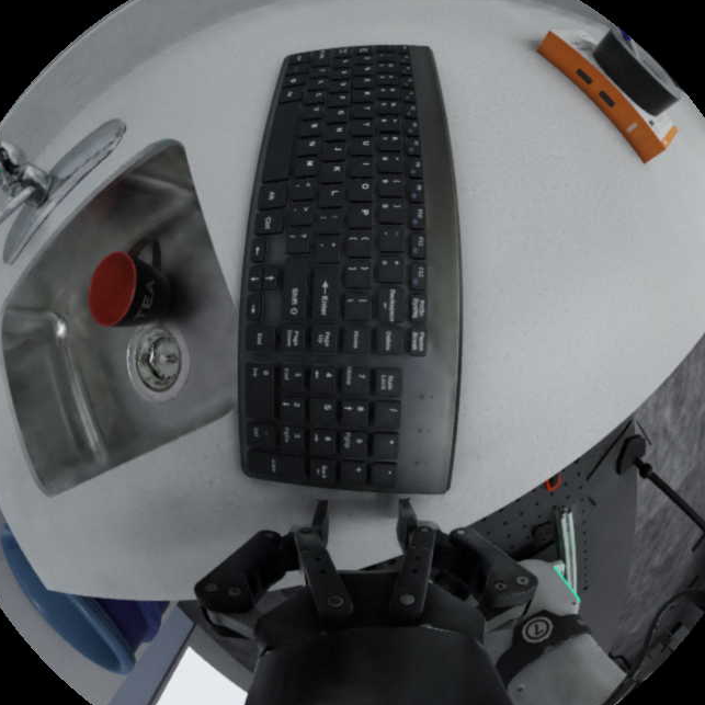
In this picture, how far from the camera is the faucet located at 117,128? Give it in cm. A rough figure will do. Reply in plain English.
The camera is 17 centimeters from the faucet located at 117,128.

Estimate the distance that separates the faucet located at 117,128 and the point at 254,47. Give it in cm. A rough figure will do. Reply in plain English.
Close to 17 centimeters.

How far off is the black keyboard located at 371,341 from whoever took this picture? Give it in cm. A rough figure will do. Reply in plain English.
Depth: 17 centimeters.

